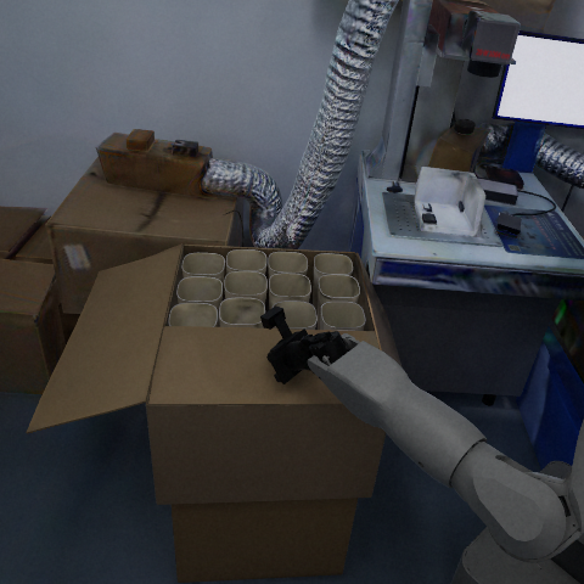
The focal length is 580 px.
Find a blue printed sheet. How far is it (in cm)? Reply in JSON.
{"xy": [550, 235], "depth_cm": 170.7}
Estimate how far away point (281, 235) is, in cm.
183.7
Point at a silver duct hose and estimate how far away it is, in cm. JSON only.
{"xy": [343, 106], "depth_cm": 155.9}
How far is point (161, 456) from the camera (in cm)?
117.9
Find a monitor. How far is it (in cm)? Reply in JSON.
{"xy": [563, 72], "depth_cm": 191.4}
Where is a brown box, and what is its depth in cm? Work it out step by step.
Position in the image: (138, 152)
Opposite edges: (97, 152), (206, 168)
Size in pixels = √((206 − 97)² + (168 − 152)²) = 110 px
True size ≈ 33.8 cm
Distance = focal length × true size / size in pixels = 580 × 33.8 / 110 = 178.2 cm
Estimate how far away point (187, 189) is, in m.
1.878
